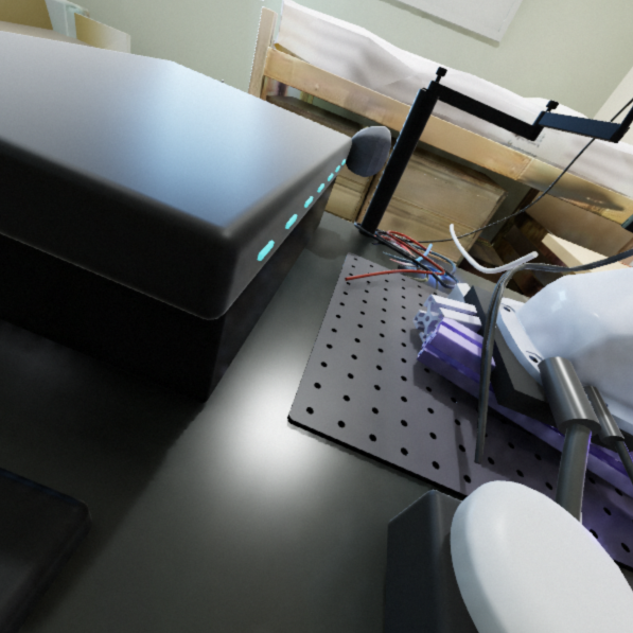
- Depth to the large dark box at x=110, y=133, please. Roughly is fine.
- 6 in
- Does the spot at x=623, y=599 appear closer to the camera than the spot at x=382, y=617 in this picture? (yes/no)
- yes
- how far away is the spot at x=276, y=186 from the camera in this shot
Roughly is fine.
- 7 in
